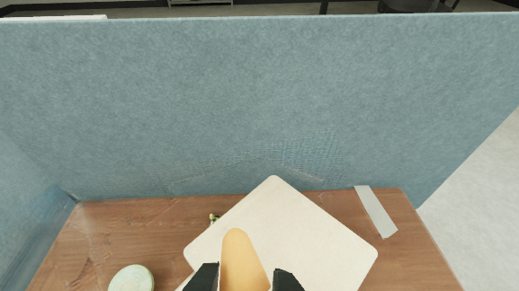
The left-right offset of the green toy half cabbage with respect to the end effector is 14.7 cm to the left.
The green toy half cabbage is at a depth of 27.5 cm.
